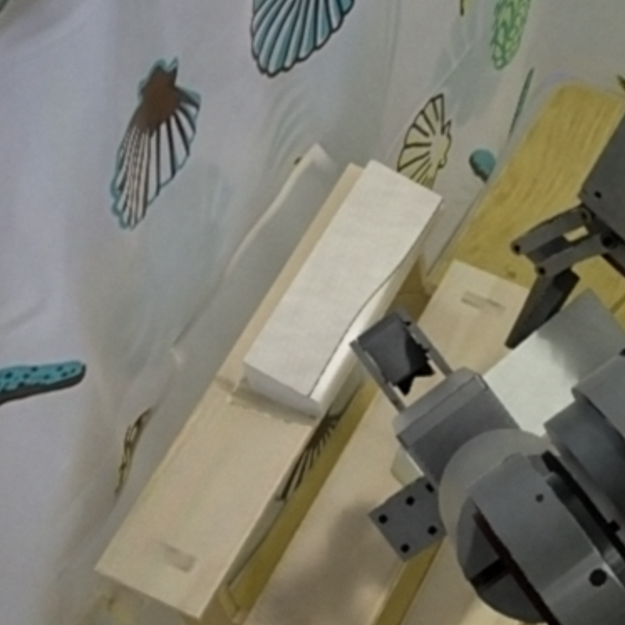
Looking through the camera, point (545, 595) is about 30.8 cm away.
Looking through the camera, the white rectangular box at (356, 242) is about 77.5 cm away.
Looking through the camera, point (464, 587) is about 80.8 cm away.
Looking through the camera, point (285, 305) is about 75.2 cm away.
Looking through the camera, point (444, 605) is about 80.3 cm away.
Looking through the camera, point (235, 513) is about 72.4 cm away.
Point (376, 599) lies at roughly 74.8 cm from the camera.
